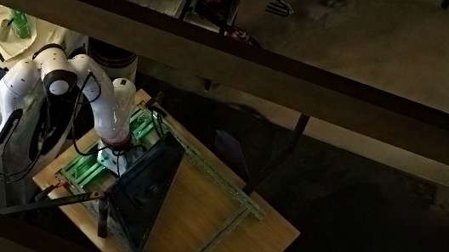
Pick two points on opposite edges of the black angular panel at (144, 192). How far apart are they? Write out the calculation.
Real size ~ 20.6 cm
Opposite edges: (115, 180), (164, 201)
Apparent size = sqrt((164 - 115)**2 + (201 - 180)**2) = 53 px
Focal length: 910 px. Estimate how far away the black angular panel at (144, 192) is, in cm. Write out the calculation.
Distance from the camera = focal length * real size / apparent size = 910 * 20.6 / 53 = 353.7 cm
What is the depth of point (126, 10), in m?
2.146
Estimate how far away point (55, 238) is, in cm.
183.9
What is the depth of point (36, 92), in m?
3.806
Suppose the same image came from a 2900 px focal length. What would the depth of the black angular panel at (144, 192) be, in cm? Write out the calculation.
Distance from the camera = focal length * real size / apparent size = 2900 * 20.6 / 53 = 1127.2 cm
